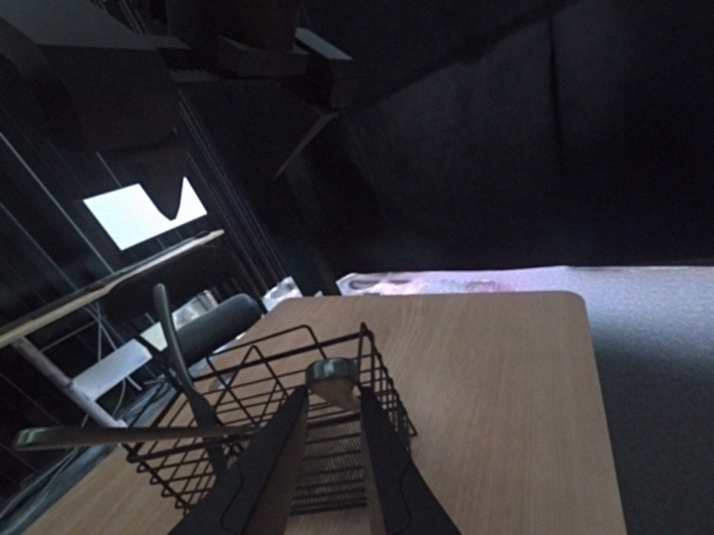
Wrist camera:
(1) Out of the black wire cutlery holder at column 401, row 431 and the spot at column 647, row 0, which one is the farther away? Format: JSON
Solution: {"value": "spot at column 647, row 0"}
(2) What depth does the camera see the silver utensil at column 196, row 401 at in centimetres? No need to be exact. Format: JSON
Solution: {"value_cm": 26}
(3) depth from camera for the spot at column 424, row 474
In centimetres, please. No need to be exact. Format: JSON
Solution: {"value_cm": 24}
